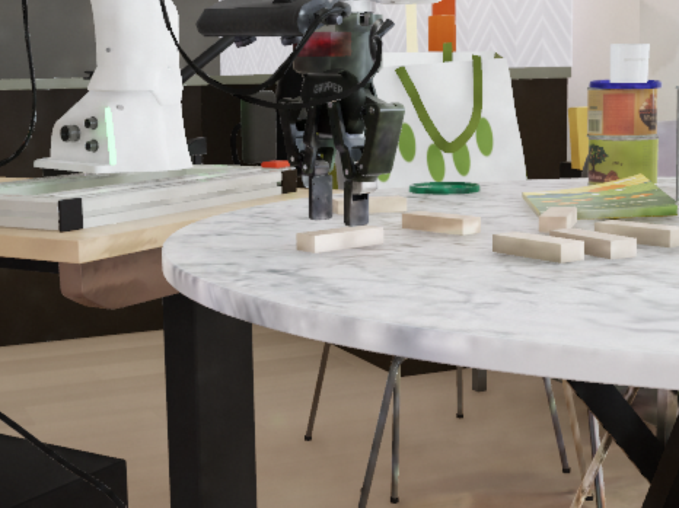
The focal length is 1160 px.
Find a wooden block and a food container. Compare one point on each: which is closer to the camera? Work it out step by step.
Wooden block: at (566, 214), depth ≈ 104.3 cm
Food container: at (615, 106), depth ≈ 140.1 cm
Compare the depths: 104.3 < 140.1
Closer: wooden block
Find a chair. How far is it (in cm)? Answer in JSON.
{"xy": [363, 495], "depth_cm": 205.9}
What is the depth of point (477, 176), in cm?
260.2
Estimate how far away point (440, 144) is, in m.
2.466
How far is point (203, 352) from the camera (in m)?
1.518
